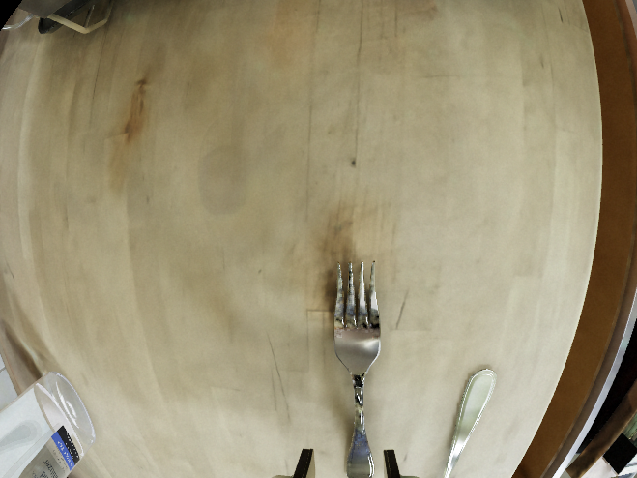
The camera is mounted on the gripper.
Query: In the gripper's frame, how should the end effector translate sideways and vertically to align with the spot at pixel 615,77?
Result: 284 millimetres to the right and 321 millimetres up.
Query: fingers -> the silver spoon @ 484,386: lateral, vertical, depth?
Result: 89 millimetres to the right, 40 millimetres up and 17 millimetres forward.
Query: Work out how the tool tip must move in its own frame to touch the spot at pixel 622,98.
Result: 283 millimetres to the right, 294 millimetres up and 12 millimetres forward.
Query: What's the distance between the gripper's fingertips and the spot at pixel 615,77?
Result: 429 millimetres.
